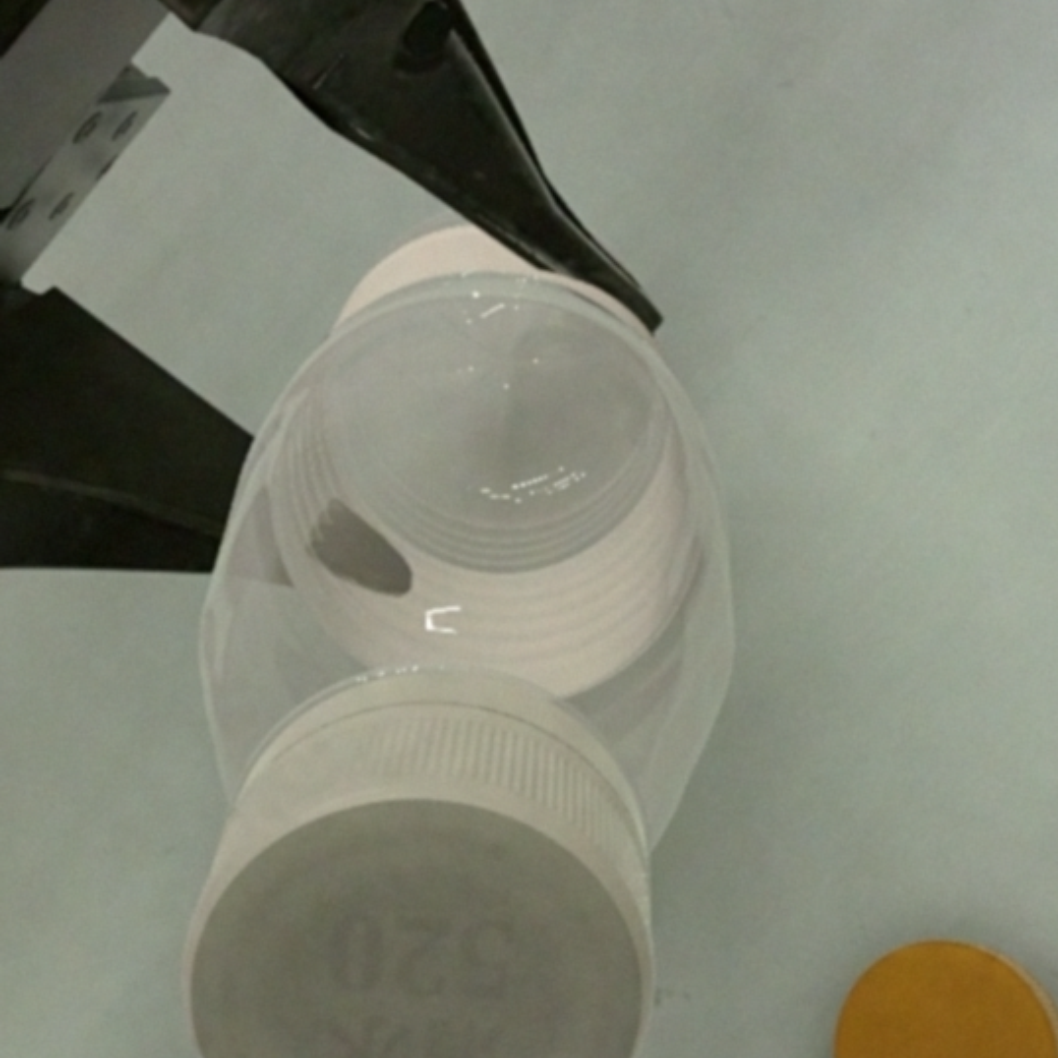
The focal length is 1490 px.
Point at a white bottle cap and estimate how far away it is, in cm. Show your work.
Pixel: (411, 834)
Edge pixels: (203, 888), (650, 888)
Apparent span = 650 - 203 = 447 px
Physical span ≈ 3.0 cm
Distance = focal length · physical span / apparent span = 1490 · 3.0 / 447 = 10.0 cm
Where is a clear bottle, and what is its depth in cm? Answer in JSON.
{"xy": [451, 528], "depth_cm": 13.0}
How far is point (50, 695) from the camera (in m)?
0.402
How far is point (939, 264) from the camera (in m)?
0.327
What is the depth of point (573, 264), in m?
0.219
